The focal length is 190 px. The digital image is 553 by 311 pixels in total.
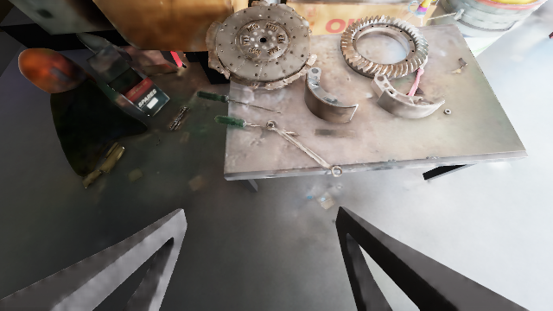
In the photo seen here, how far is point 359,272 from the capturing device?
0.089 metres

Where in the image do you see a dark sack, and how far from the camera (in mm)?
(82, 136), 962 mm

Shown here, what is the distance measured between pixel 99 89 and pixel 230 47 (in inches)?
39.15

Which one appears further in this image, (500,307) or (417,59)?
(417,59)

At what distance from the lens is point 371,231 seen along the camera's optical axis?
78mm

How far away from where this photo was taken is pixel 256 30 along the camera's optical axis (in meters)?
0.610

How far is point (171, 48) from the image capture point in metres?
0.832

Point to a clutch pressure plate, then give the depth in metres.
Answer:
[210,44], 0.615 metres

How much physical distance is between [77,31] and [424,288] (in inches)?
67.47

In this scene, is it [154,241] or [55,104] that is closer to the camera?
[154,241]

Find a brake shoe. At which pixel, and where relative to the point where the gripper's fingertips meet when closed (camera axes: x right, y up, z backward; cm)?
(327, 106), offset (15.0, 17.0, -40.7)

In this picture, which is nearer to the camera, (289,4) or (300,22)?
(300,22)

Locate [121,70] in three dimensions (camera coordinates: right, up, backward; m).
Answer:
(-0.770, 0.423, -0.933)

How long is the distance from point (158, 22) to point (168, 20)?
39 millimetres

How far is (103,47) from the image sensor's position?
113.4 centimetres

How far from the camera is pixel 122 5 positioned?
2.200ft

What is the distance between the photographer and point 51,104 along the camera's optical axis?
39.32 inches

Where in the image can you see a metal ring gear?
[401, 28]

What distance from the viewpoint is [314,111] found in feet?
1.873

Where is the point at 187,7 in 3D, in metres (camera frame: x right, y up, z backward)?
(-0.322, 0.539, -0.683)

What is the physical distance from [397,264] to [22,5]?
1758mm
